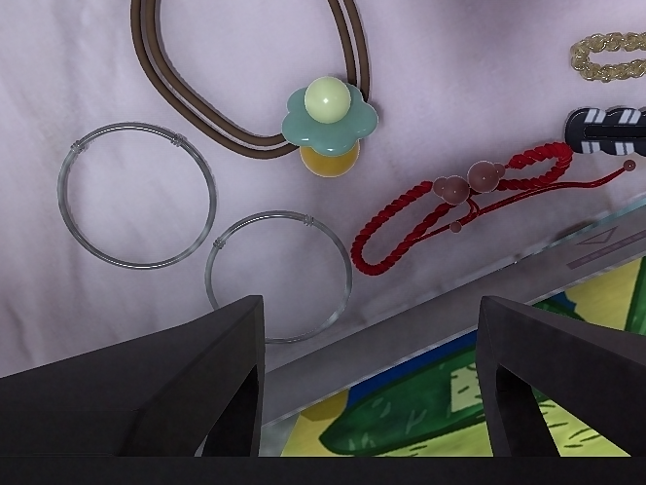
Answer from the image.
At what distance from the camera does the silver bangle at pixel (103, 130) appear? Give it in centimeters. 19.4
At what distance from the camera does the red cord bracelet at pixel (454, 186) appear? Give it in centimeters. 20.0
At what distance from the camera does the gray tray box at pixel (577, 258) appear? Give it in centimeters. 19.3
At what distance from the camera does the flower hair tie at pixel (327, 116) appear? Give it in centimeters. 17.5
